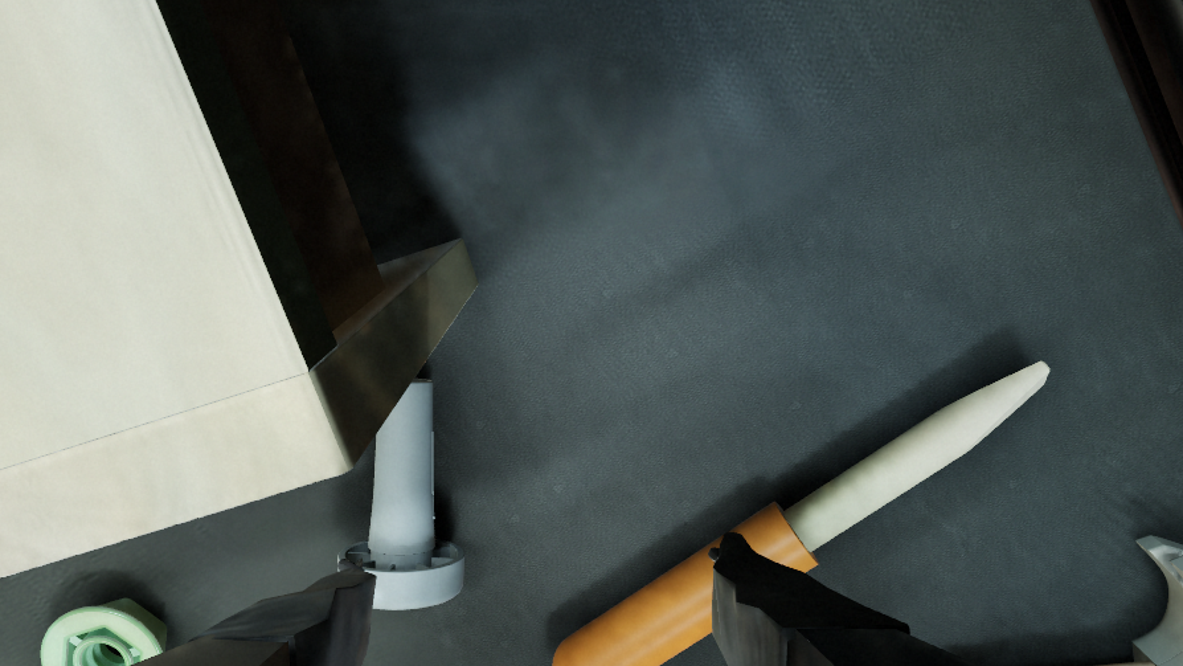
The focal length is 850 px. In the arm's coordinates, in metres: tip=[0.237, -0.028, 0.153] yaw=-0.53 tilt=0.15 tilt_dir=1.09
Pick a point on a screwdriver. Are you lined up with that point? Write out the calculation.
Screwdriver: at (913, 452)
Spot straight below the gripper: (557, 382)
Gap right in the picture ≈ 0.091 m
Gap up in the picture ≈ -0.014 m
Picture right, in the arm's axes = (cos(yaw), sin(yaw)) = (cos(-0.53), sin(-0.53)) = (0.863, -0.506)
Picture up, in the arm's axes = (-sin(yaw), cos(yaw)) = (0.506, 0.863)
Move = gap right × picture right + gap up × picture up = 0.091 × (0.863, -0.506) + (-0.014) × (0.506, 0.863) = (0.071, -0.058) m
New position = tip + move = (0.237, -0.028) + (0.071, -0.058) = (0.308, -0.086) m
Distance to move = √(0.071² + (-0.058)²) = 0.092 m
Lined up (within 0.02 m)? 0.092 ≥ 0.02, so no
